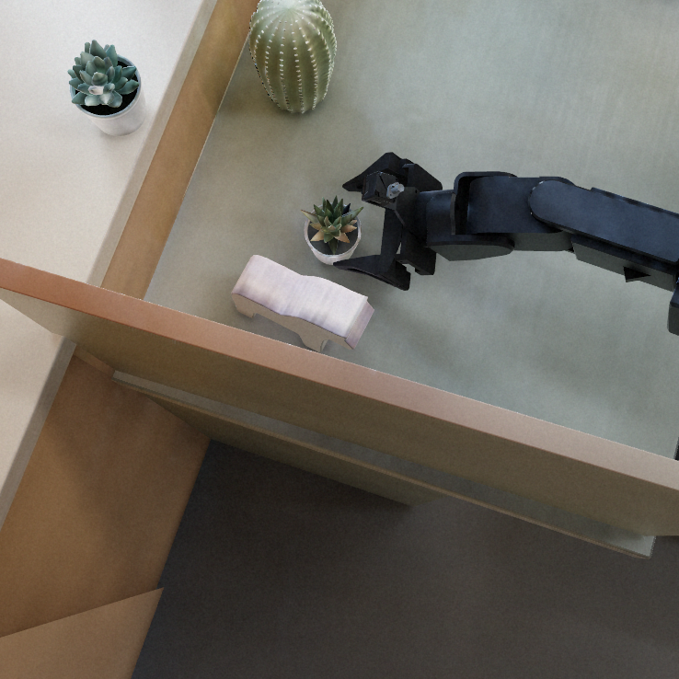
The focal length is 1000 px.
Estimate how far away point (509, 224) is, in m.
0.951
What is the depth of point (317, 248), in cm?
106.4
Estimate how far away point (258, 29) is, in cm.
100.0
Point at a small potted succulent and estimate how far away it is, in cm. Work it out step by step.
Position in the image: (327, 236)
Edges: (304, 234), (360, 225)
Apparent size = √((360 - 304)² + (234 - 225)²) = 57 px
Physical size ≈ 6.0 cm
Depth = focal length · physical size / apparent size = 1000 · 6.0 / 57 = 105.3 cm
